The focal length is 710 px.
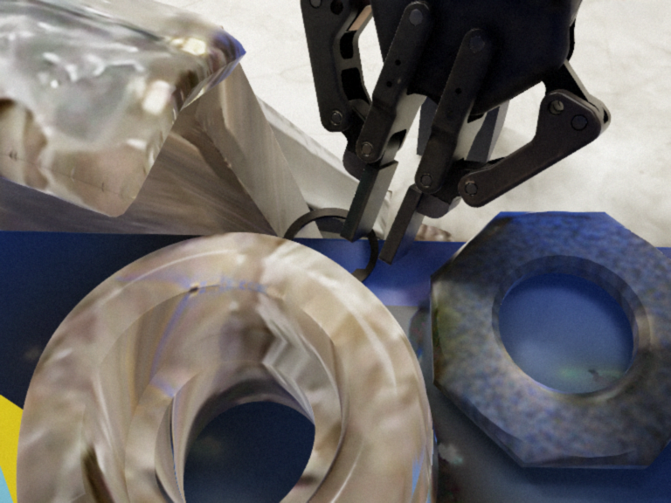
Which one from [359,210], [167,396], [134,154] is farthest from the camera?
[359,210]

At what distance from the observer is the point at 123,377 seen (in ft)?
0.765

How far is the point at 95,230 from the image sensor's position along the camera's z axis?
1.356 ft

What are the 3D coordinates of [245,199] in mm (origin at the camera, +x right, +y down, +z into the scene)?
(-36, -21, 288)

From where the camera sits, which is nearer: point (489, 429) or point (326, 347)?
point (326, 347)

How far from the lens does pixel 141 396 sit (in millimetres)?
247

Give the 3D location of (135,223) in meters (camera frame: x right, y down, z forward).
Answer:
(-0.105, -0.015, 0.373)

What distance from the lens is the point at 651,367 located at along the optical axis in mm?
285

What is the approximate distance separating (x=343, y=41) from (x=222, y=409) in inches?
6.55

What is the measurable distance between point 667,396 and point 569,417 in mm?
40

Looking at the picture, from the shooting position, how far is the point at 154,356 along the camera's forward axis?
0.804ft

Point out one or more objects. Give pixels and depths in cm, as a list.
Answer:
- wrapped brown rings (287, 298): 22.9 cm
- hub nut (616, 259): 30.9 cm
- dark circlip (335, 211): 34.2 cm

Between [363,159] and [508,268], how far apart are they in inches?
3.12

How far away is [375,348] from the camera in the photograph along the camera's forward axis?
21.7 cm

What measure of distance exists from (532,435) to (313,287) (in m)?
0.112

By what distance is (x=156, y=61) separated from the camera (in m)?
0.187

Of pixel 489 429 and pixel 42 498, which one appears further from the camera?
pixel 489 429

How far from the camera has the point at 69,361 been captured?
0.722 ft
